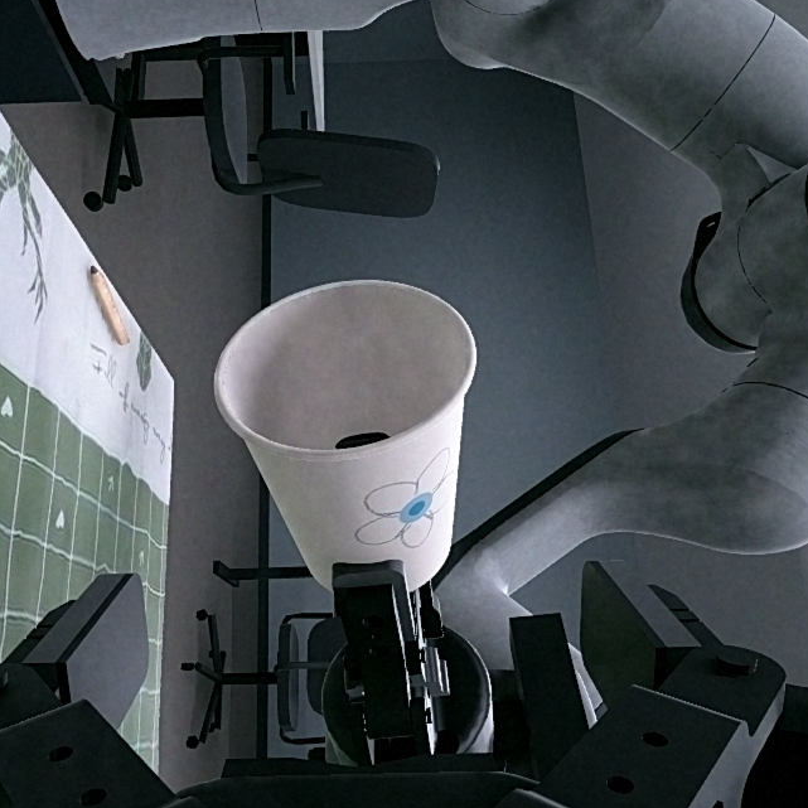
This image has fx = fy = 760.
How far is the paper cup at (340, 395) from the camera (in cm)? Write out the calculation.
Actual span ~ 9.6 cm
Edge pixels: (315, 579), (357, 280)
Apparent span = sqrt((357 - 315)**2 + (579 - 280)**2) = 302 px
Distance = focal length * actual span / apparent span = 760 * 9.6 / 302 = 24.2 cm
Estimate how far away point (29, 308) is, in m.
0.511
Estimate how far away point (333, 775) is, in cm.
8.4
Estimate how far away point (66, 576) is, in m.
0.558
